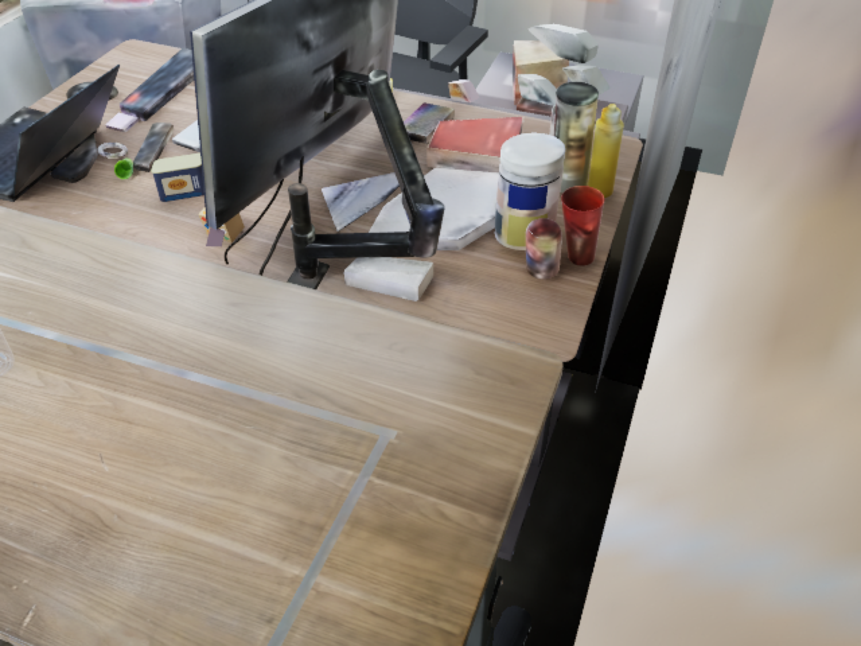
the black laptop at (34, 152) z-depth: 1.72 m
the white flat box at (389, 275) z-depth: 1.55 m
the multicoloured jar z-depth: 1.52 m
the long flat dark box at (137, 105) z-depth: 2.00 m
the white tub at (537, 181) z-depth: 1.53 m
